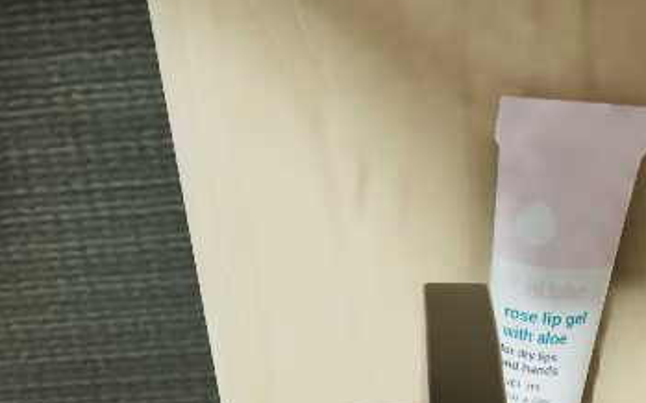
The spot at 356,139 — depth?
I'd estimate 0.233m.
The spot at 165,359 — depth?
I'd estimate 1.179m.
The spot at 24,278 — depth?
I'd estimate 1.151m.
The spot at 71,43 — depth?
I'd estimate 1.057m.
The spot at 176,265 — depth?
I'd estimate 1.137m.
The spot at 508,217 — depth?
I'd estimate 0.230m.
